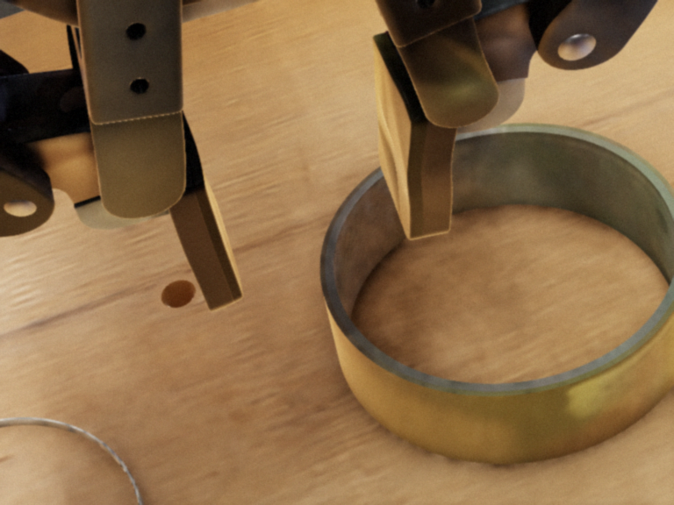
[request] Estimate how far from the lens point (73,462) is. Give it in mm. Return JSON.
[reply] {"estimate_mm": 294}
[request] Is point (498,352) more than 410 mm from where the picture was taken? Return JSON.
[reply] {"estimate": false}
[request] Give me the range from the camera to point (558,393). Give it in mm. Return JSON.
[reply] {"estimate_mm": 255}
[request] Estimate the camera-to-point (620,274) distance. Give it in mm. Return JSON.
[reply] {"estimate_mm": 302}
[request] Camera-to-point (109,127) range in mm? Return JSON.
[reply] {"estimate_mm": 164}
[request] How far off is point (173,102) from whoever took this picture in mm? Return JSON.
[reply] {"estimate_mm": 154}
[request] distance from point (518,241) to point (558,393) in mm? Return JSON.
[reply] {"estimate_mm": 67}
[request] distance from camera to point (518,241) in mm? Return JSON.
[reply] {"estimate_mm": 315}
